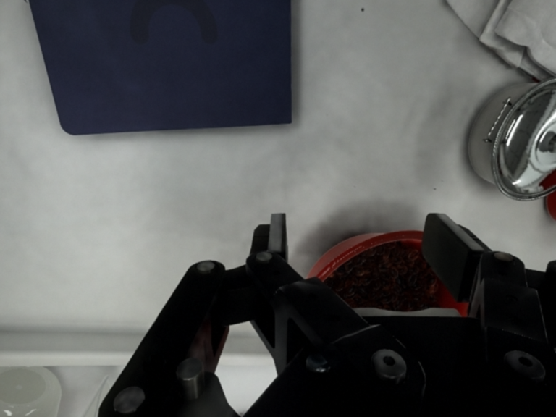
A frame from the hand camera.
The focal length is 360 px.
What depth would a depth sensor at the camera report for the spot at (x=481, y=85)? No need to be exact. It's 30 cm away.
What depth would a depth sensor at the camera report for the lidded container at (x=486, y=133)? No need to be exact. It's 29 cm away.
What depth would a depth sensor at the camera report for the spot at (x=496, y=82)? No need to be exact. It's 30 cm away.
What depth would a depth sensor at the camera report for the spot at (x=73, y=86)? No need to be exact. It's 21 cm away.
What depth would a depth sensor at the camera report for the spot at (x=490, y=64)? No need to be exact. It's 29 cm away.
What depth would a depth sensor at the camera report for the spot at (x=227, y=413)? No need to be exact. It's 7 cm away.
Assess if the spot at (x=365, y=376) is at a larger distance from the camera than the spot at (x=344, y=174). no
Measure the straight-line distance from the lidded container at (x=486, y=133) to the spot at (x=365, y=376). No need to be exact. Just about 28 cm.
